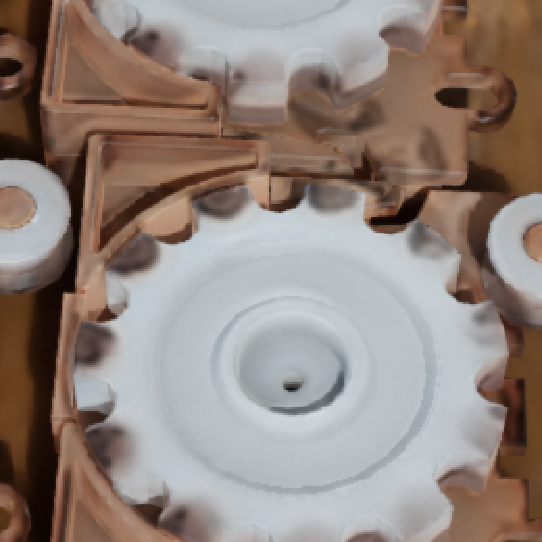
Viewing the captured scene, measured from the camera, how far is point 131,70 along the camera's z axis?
26.1 cm

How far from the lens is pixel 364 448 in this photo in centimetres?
23.5

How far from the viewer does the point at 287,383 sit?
0.806 ft

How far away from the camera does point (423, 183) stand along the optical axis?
265 mm

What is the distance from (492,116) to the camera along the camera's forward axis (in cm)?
26.7

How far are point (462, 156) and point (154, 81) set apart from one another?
0.121ft

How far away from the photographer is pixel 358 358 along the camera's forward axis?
240 mm

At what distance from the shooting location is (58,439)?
0.787 ft

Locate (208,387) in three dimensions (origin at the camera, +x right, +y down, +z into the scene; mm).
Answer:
(-7, 12, 239)

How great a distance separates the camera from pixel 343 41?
261 millimetres

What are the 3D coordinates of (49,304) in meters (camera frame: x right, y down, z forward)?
(-0.027, 0.004, 0.276)

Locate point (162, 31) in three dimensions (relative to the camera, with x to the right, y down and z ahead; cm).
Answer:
(-1.3, -2.8, 26.1)

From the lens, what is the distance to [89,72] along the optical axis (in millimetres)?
269

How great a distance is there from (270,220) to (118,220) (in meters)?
0.020
